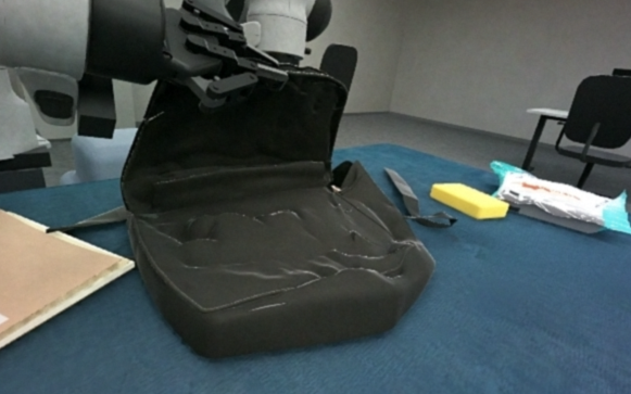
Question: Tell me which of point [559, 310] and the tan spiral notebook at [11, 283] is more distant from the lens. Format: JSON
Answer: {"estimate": "point [559, 310]"}

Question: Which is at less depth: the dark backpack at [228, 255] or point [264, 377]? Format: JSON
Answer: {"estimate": "point [264, 377]"}

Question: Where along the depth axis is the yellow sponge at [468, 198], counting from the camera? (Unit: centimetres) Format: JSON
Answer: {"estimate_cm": 58.8}

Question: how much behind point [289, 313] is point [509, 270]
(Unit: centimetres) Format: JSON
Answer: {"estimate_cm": 16.2}

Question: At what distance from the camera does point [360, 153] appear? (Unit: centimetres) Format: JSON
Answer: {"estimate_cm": 90.9}

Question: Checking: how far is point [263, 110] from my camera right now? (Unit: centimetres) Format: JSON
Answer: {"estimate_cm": 38.9}

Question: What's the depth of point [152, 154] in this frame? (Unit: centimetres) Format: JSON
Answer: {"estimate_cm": 37.7}

